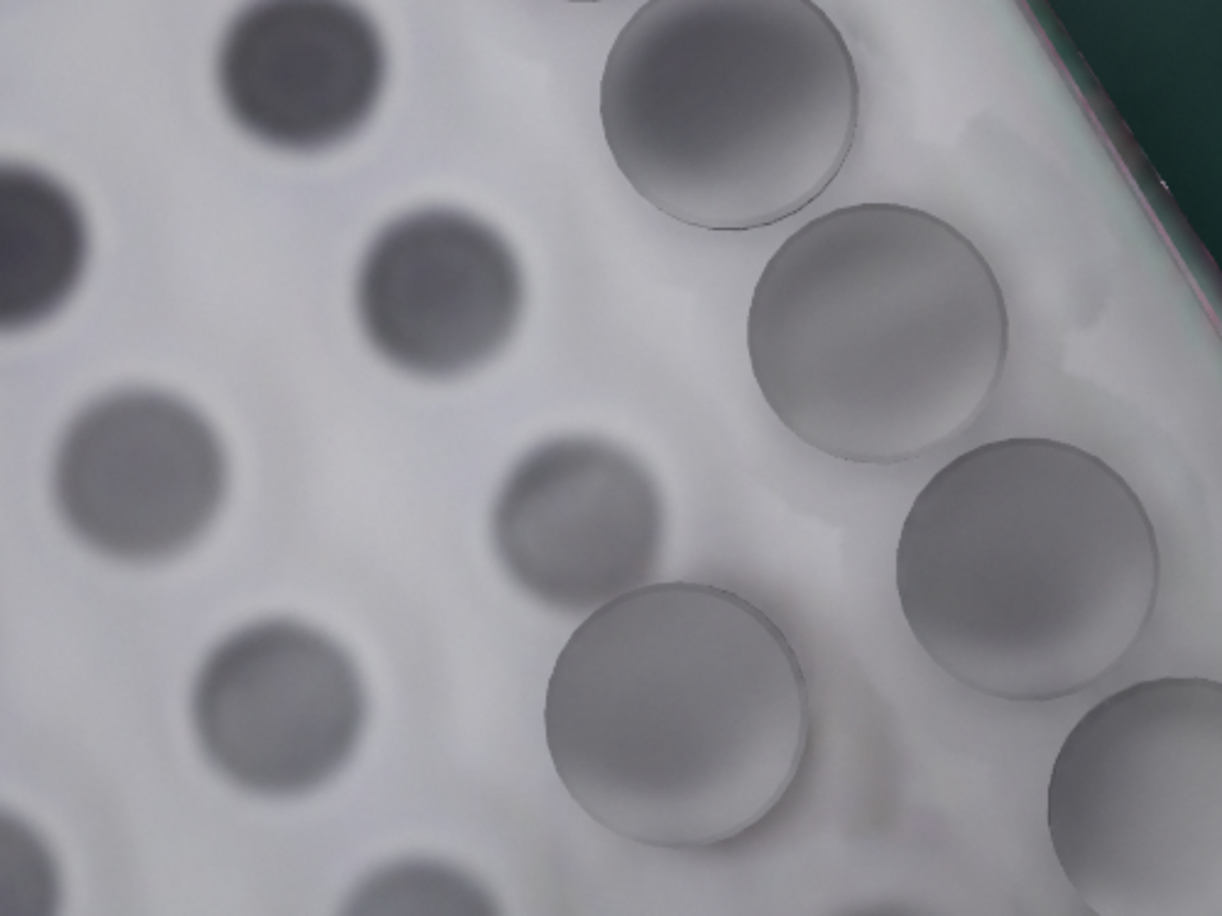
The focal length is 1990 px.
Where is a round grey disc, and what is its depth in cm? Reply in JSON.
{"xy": [767, 67], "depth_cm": 15.2}
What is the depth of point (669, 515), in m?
0.153
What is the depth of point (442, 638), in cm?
15.3
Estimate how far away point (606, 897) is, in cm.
15.1
